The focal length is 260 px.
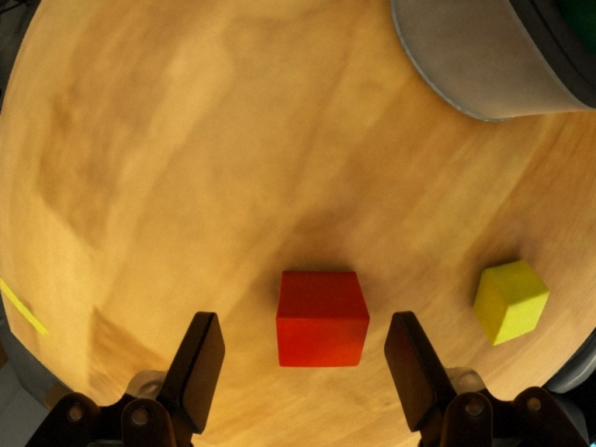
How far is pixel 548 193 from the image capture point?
9.7 centimetres

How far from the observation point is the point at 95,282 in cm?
12.4

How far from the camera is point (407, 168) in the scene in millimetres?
98

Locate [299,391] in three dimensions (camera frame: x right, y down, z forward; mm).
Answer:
(1, 112, 148)

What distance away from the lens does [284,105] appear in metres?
0.091

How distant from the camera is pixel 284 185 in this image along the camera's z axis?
0.102m

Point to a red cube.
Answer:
[319,317]

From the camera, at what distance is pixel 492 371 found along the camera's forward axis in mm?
148

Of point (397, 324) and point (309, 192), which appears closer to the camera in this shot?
point (397, 324)

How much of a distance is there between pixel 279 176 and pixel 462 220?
0.086 meters

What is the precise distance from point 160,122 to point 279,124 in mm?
51

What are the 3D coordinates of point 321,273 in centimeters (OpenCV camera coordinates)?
(1.0, 2.2, 11.1)

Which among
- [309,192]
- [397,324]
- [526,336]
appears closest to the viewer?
[397,324]

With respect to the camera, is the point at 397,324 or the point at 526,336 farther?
the point at 526,336

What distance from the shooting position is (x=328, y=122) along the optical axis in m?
0.093

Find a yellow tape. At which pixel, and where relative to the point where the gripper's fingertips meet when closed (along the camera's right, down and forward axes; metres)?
(36, 325), offset (-0.267, 0.067, 0.061)

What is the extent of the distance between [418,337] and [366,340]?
0.069 meters

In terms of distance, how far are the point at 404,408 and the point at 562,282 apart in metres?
0.174

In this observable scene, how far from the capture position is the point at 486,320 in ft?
0.349
